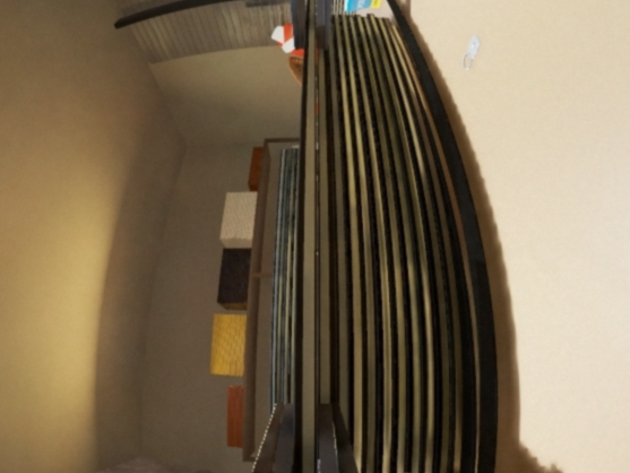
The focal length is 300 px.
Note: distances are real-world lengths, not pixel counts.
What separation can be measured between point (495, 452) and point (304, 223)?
0.557ft

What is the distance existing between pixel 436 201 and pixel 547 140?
16.0 centimetres

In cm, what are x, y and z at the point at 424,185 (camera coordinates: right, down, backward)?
(10.1, -4.8, -26.3)

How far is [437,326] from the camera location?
8.43 inches

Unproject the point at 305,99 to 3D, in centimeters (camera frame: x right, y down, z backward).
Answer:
(-0.7, -10.3, -20.8)

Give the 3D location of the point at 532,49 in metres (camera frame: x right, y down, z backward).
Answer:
(0.098, -0.086, -0.093)

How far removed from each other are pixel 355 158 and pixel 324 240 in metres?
0.112

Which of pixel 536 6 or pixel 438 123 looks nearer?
pixel 536 6

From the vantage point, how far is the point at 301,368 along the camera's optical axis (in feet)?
0.438

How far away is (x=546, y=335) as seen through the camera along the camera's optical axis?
0.096 meters

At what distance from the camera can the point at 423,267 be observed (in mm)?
230

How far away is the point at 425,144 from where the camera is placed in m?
0.281

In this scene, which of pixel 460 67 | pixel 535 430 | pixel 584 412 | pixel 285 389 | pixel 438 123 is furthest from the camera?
pixel 285 389

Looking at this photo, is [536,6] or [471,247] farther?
[471,247]

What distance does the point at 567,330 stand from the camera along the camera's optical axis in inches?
3.29

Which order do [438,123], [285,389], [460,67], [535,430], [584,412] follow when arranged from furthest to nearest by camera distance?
[285,389] > [438,123] > [460,67] > [535,430] > [584,412]

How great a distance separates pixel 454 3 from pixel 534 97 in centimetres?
11.7

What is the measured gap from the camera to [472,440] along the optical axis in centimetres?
16.7

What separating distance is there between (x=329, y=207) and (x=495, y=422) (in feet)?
0.569

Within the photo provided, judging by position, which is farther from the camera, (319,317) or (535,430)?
(319,317)

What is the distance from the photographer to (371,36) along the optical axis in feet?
1.187

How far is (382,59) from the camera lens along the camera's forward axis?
33.3cm

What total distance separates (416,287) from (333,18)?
1.367ft
